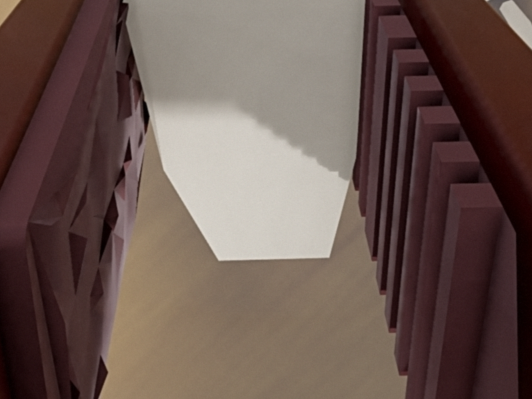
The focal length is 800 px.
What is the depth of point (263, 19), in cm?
6.6
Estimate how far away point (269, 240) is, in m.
0.078
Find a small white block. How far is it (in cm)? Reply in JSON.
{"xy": [223, 7], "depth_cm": 6.6}
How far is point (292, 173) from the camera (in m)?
0.074
